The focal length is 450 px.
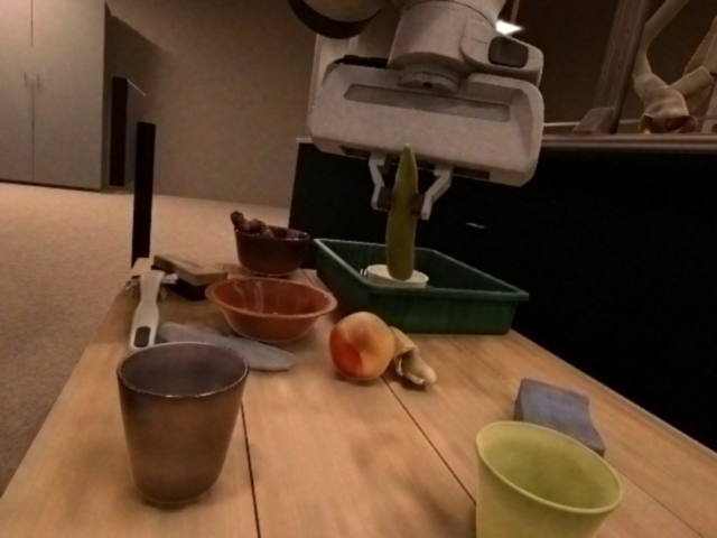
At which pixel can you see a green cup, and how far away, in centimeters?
[537,472], 29.9 centimeters

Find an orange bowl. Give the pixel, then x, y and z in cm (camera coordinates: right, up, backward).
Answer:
(285,313), at (-10.1, -6.1, -62.5)

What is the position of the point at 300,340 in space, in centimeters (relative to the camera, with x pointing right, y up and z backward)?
(-7.2, -8.9, -56.6)

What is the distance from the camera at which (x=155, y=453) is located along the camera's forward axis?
0.26 m

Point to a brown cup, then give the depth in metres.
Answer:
(182, 386), 0.317 metres

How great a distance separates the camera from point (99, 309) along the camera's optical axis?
1.74m

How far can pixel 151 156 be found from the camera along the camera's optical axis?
3.826 feet

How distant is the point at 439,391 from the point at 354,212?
1490 millimetres

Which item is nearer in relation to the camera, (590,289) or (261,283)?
(261,283)

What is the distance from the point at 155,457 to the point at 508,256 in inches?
36.40

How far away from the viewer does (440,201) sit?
1.32m

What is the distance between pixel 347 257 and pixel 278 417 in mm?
544

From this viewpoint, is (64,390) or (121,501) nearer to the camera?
(121,501)

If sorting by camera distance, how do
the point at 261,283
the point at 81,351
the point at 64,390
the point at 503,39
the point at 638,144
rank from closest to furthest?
the point at 503,39, the point at 64,390, the point at 261,283, the point at 638,144, the point at 81,351

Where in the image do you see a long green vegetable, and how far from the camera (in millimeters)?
[407, 182], 371 millimeters

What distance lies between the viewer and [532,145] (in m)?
0.35

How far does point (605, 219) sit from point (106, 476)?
838 mm

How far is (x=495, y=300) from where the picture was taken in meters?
0.67

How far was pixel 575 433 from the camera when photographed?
379mm

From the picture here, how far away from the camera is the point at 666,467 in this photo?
0.40m

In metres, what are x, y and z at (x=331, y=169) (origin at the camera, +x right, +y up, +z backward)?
(-0.136, 0.491, -2.243)
